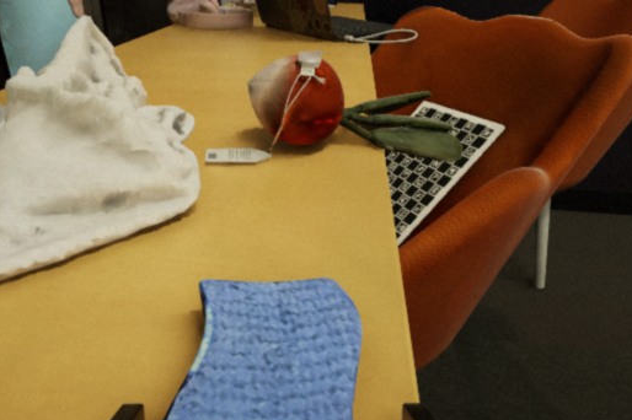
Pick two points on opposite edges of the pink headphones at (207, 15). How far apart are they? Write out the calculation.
Real size ≈ 20.4 cm
Opposite edges: (167, 15), (252, 15)
Size in the image = 252 − 167 = 85 px
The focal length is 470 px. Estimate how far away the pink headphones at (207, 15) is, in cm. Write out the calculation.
Depth = focal length × real size / size in the image = 470 × 20.4 / 85 = 112.8 cm
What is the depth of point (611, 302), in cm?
142.3
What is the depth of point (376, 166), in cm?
37.8
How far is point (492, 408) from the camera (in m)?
1.087
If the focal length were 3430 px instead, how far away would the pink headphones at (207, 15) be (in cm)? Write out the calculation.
Depth = focal length × real size / size in the image = 3430 × 20.4 / 85 = 823.2 cm
